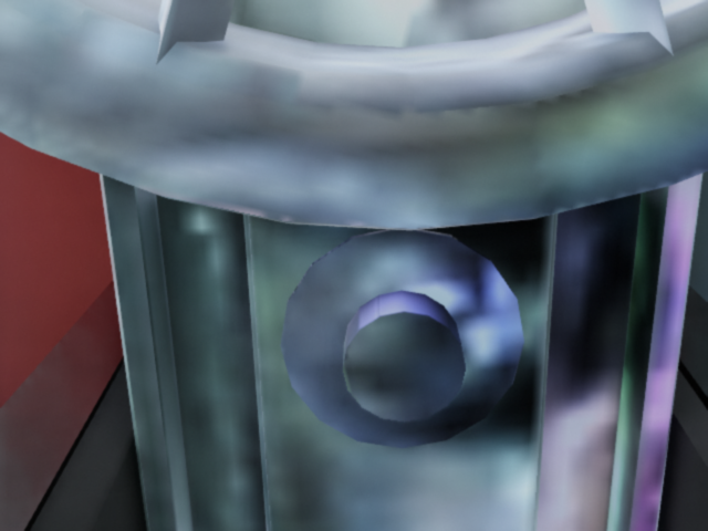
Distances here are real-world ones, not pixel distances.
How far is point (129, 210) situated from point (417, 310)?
0.050ft

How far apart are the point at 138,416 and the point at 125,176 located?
0.83 inches

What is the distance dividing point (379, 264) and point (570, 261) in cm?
1.2

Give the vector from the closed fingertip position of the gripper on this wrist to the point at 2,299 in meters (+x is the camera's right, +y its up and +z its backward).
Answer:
(-0.055, 0.001, -0.048)

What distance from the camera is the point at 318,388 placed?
0.146 feet

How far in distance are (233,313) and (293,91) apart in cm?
2.3

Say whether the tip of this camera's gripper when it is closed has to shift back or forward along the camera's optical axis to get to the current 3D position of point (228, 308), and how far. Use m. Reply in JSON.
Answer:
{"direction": "back", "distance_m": 0.028}

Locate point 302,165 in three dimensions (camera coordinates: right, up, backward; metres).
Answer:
(-0.002, 0.003, -0.029)

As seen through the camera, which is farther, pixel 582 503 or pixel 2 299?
pixel 2 299

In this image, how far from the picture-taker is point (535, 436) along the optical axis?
0.046 meters

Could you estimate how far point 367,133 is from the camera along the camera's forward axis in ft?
0.093

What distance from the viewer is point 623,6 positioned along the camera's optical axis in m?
0.029

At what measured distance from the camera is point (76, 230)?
0.398ft

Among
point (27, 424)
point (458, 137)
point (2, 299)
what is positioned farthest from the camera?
point (2, 299)

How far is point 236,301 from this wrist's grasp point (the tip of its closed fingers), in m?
0.030

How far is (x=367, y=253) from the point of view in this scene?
0.137 ft

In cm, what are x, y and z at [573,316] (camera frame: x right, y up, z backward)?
(1.3, -0.3, -4.9)

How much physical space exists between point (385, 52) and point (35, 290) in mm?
102

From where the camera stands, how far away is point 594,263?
4.7cm

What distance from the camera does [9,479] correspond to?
1.74 inches

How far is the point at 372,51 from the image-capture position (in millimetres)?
36

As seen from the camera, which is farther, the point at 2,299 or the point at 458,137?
the point at 2,299

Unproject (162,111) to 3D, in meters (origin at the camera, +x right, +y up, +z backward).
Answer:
(-0.006, 0.005, -0.028)

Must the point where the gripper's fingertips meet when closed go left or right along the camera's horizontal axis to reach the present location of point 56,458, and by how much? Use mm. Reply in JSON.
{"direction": "left", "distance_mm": 19}

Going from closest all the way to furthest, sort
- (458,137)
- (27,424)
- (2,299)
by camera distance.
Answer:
(458,137) → (27,424) → (2,299)

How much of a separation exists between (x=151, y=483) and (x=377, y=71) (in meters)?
0.029

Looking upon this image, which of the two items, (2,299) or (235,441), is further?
(2,299)
